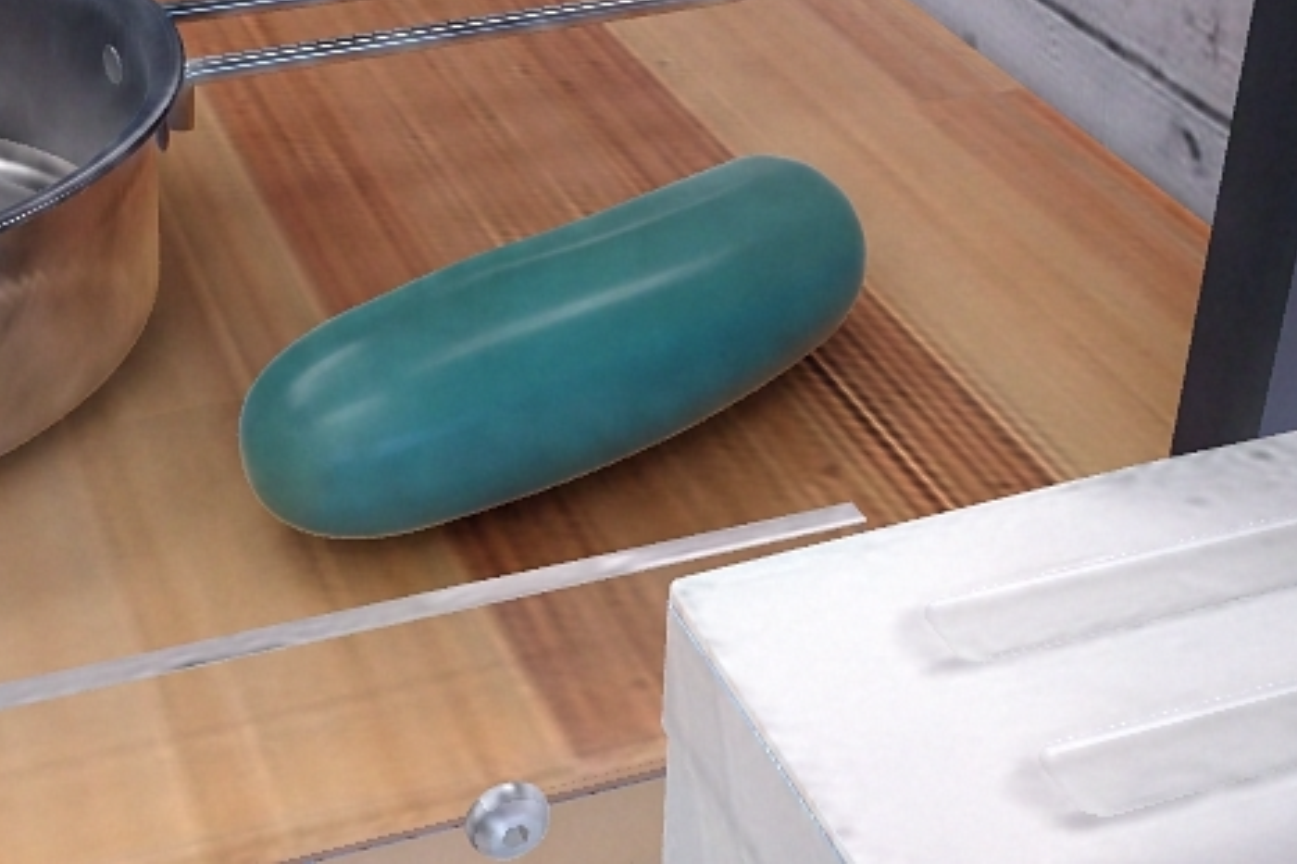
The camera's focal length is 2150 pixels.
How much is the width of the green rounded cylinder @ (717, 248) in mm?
23 millimeters
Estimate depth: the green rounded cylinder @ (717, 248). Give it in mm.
210 millimeters
